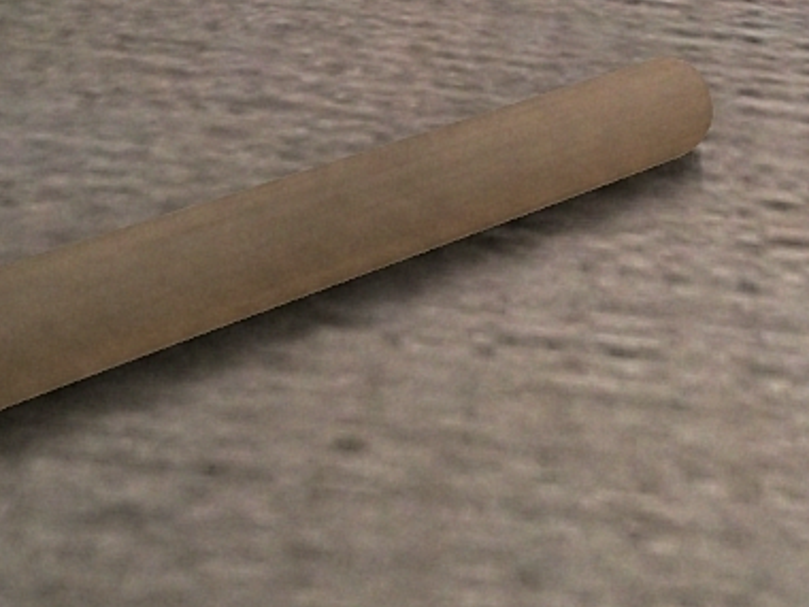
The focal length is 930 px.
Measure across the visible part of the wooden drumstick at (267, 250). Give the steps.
Real size ≈ 1.4 cm
Edges: (245, 189), (286, 302)
Apparent size = √((286 - 245)² + (302 - 189)²) = 120 px
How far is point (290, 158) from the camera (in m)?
0.136
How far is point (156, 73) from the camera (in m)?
0.147
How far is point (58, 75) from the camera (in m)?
0.144
